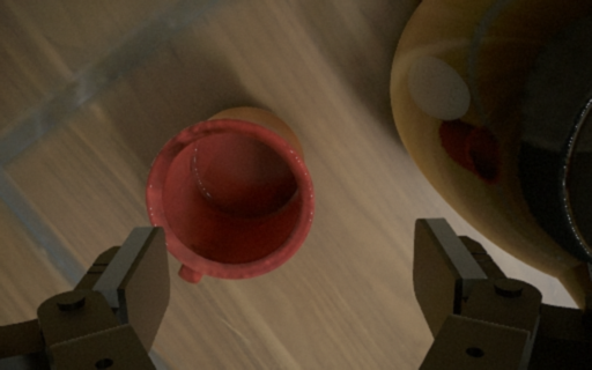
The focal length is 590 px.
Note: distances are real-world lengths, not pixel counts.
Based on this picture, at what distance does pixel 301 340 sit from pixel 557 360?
0.347m

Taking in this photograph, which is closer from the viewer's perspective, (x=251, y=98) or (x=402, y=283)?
(x=251, y=98)

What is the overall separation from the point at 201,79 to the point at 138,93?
1.71 inches

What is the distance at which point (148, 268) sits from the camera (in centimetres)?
13.6

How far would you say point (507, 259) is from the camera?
41.3cm

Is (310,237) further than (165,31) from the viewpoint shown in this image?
Yes

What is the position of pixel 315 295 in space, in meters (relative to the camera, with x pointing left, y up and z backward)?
(-0.014, -0.080, -0.427)

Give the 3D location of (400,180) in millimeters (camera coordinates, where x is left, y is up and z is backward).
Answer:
(-70, 3, -399)

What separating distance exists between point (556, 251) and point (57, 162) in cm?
32.3

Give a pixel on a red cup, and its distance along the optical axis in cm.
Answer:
(254,189), 40.3 cm

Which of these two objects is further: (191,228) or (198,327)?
(198,327)

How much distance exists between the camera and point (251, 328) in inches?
17.24

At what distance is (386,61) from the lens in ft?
1.232

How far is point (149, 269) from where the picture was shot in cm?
13.7

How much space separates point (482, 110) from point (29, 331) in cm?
17.5

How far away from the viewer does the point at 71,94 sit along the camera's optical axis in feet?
1.278

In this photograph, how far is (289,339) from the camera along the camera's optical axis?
439 millimetres

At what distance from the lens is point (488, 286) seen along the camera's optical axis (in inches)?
4.44
